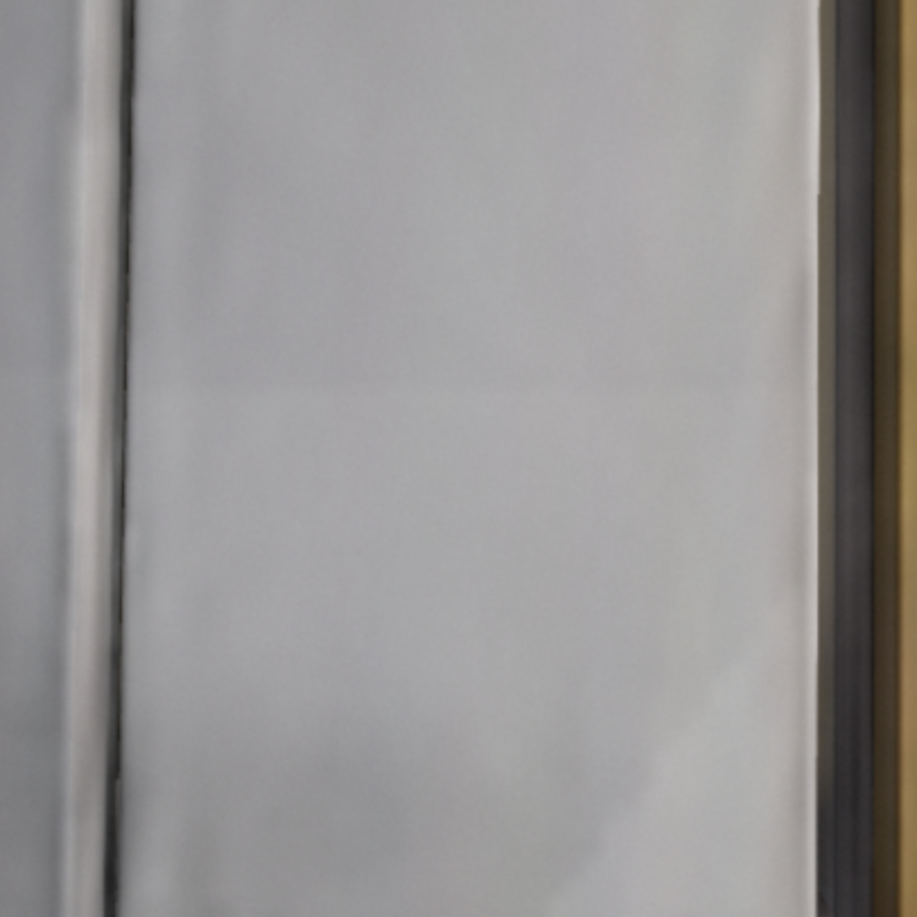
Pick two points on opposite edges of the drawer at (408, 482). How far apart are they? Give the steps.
Real size ≈ 13.9 cm
Opposite edges: (124, 481), (817, 485)
Size in the image = sqrt((817 - 124)^2 + (485 - 481)^2) = 693 px
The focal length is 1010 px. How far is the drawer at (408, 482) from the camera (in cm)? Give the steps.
Distance = focal length * real size / size in the image = 1010 * 13.9 / 693 = 20.3 cm
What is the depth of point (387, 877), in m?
0.20
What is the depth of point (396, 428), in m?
0.20
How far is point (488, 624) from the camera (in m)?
0.20
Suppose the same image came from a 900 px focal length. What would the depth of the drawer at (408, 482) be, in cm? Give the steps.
Distance = focal length * real size / size in the image = 900 * 13.9 / 693 = 18.1 cm
